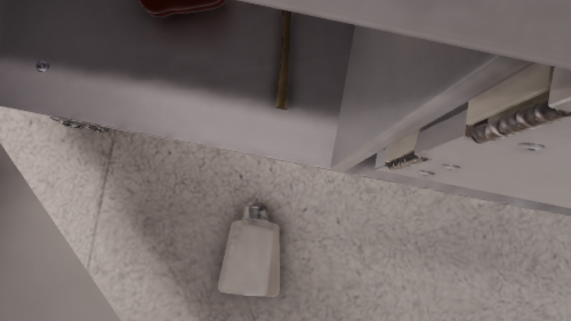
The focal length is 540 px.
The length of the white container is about 75 mm.
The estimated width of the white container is 43 mm.
